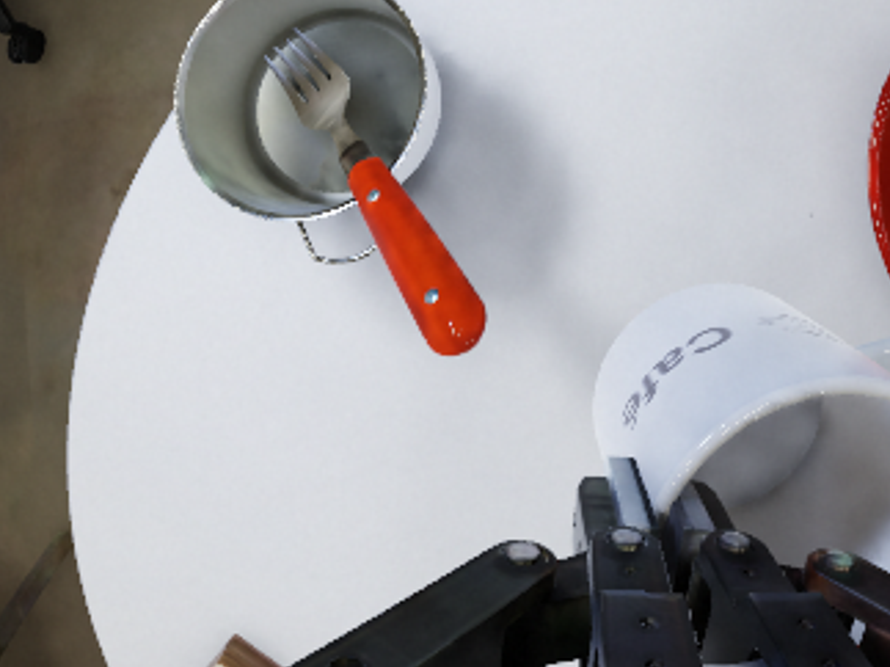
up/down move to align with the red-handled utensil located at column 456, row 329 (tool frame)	up 3.1 cm
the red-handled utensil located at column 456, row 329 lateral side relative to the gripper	left
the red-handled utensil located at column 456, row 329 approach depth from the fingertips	3.5 cm
